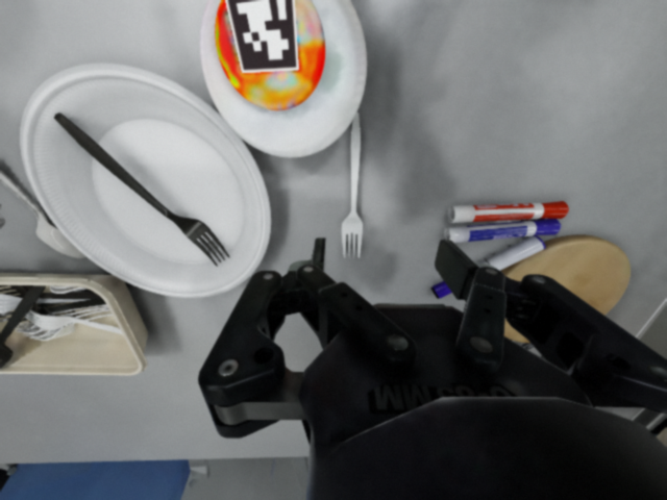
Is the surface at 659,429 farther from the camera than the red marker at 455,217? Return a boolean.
False
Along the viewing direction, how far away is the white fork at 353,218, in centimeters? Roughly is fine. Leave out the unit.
26
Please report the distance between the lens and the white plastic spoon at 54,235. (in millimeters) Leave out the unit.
265
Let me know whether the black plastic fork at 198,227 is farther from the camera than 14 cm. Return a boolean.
True
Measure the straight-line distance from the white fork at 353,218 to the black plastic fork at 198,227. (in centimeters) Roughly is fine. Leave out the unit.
17
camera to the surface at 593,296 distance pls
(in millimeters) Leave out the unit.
303
